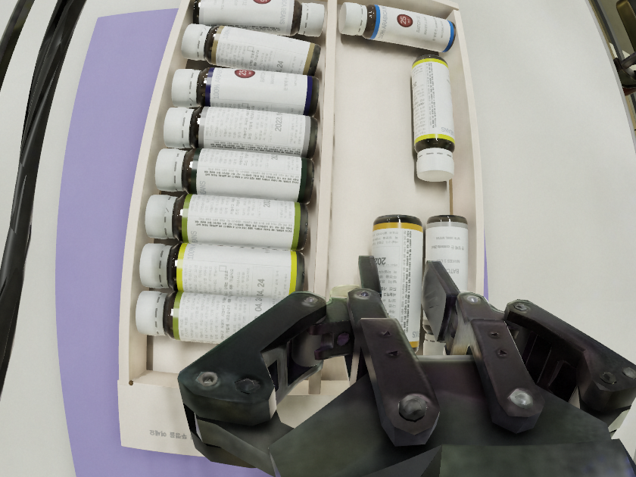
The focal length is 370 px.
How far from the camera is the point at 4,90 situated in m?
0.174

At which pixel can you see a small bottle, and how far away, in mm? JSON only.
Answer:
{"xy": [246, 276], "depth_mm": 164}

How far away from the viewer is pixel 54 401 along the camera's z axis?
0.160m

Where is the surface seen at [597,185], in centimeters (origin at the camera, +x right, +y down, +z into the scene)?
(24.1, -4.7, 25.2)

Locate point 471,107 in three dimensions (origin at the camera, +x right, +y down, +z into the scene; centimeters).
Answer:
(9.1, -7.8, 19.8)

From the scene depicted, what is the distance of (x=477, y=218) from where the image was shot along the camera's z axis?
0.188m

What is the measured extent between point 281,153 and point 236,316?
0.083m

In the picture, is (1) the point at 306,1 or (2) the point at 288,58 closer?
(2) the point at 288,58

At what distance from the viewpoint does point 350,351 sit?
0.408 feet

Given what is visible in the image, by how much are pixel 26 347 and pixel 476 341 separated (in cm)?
22.7

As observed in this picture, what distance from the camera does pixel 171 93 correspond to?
173mm

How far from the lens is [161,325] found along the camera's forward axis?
6.15 inches

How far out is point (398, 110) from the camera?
0.714 ft

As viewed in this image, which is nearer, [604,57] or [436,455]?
[436,455]

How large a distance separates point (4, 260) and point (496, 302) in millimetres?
245

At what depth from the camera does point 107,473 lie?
0.157 m

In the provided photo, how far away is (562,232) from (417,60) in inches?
6.49

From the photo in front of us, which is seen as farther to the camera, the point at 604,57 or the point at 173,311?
the point at 604,57
